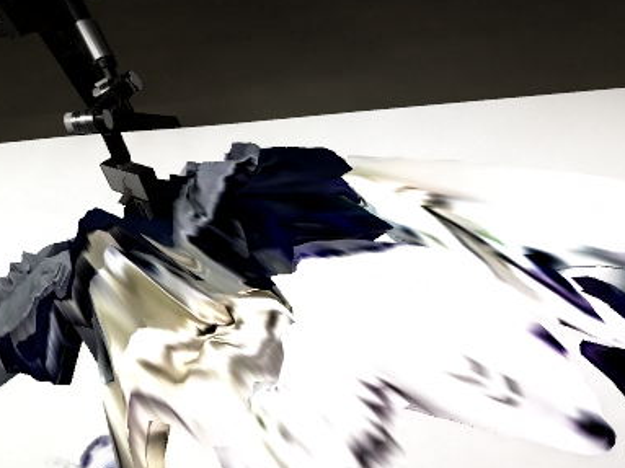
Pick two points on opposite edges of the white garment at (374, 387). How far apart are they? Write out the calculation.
Actual size ≈ 75.5 cm
Opposite edges: (220, 466), (526, 310)
Size in the image = √((526 − 220)² + (466 − 310)²) = 343 px
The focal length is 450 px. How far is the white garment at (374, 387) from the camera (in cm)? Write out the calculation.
Depth = focal length × actual size / size in the image = 450 × 75.5 / 343 = 99.1 cm
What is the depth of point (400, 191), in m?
1.17
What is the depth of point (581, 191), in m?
1.12
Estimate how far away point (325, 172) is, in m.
1.32
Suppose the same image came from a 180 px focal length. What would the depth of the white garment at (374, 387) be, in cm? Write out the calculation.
Depth = focal length × actual size / size in the image = 180 × 75.5 / 343 = 39.6 cm
